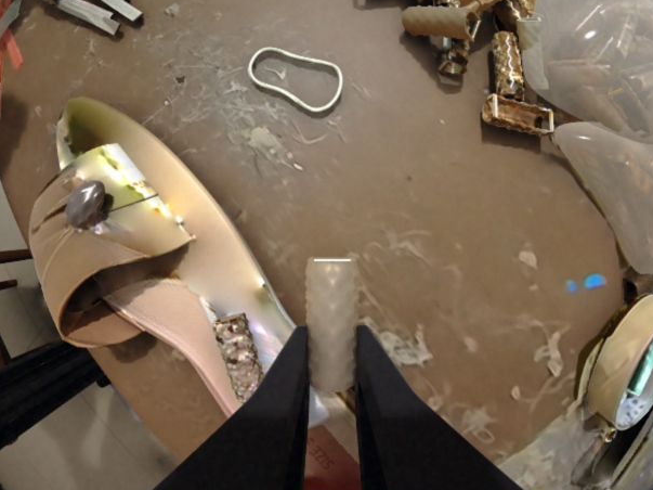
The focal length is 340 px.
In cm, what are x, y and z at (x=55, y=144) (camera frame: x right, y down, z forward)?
(-15.6, -5.7, 14.3)

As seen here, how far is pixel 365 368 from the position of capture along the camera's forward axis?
0.066m

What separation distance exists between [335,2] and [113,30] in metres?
0.123

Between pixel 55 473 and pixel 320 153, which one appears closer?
pixel 320 153

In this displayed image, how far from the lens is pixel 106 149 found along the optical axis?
0.120 metres

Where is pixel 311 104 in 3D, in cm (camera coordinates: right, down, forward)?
(-0.7, -6.3, 14.2)

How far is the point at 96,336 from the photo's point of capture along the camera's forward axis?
0.119 metres

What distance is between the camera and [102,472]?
926 mm

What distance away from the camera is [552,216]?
144mm

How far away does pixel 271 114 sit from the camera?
142 mm

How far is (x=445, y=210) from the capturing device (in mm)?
144

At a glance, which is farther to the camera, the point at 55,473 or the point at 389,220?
the point at 55,473

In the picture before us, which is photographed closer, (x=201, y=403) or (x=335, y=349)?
(x=335, y=349)

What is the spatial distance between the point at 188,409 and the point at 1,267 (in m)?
1.400

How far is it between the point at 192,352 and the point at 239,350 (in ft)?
0.097

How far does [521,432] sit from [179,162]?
229 millimetres

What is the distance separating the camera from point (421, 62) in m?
0.140
